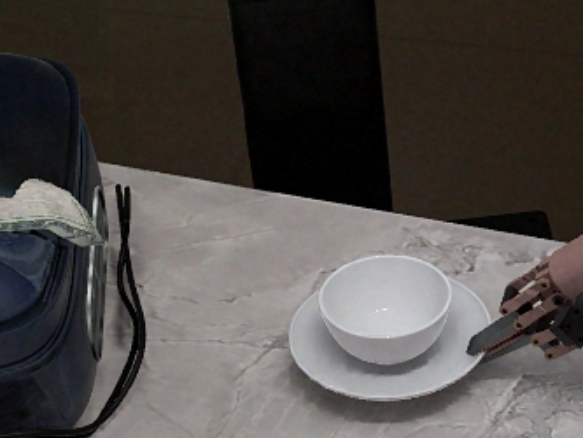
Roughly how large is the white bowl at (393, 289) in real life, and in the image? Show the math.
Real span ≈ 11.2 cm
Edge pixels: (320, 309), (449, 309)
Span in the image = 449 − 320 = 129 px
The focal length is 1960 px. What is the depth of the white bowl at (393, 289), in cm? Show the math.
Distance = focal length × real span / span in the image = 1960 × 11.2 / 129 = 170.2 cm
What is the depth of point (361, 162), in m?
1.99
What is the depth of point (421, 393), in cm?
162.9
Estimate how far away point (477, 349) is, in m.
1.67
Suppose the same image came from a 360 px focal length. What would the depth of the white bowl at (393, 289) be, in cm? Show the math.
Distance = focal length × real span / span in the image = 360 × 11.2 / 129 = 31.3 cm
